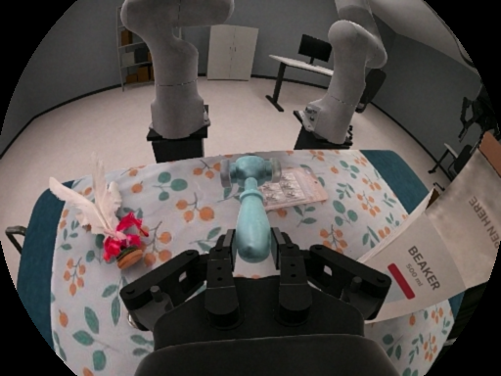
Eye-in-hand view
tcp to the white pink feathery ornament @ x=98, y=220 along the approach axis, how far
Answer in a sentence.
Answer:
Counting only the direction the gripper points, the white pink feathery ornament @ x=98, y=220 is ahead of the jaw tips by 41 mm.
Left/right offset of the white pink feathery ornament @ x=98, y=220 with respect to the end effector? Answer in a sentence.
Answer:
The left-right offset of the white pink feathery ornament @ x=98, y=220 with respect to the end effector is 225 mm to the left.
